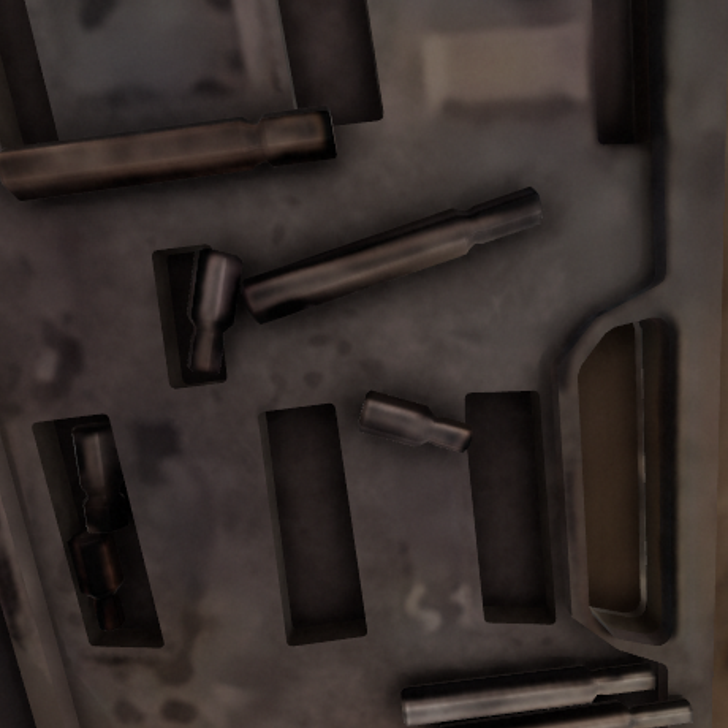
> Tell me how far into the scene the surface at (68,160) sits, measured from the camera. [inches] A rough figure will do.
6 inches.
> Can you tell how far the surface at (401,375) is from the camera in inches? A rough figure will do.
It's roughly 6 inches from the lens.
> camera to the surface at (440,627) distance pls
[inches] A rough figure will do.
Roughly 6 inches from the viewpoint.
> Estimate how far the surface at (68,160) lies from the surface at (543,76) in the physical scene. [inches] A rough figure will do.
roughly 4 inches
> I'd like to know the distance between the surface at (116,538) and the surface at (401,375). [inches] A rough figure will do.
The distance is about 4 inches.
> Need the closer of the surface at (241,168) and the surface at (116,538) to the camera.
The surface at (241,168), I think.
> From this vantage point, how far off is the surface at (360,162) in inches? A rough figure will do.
Looks like 6 inches.
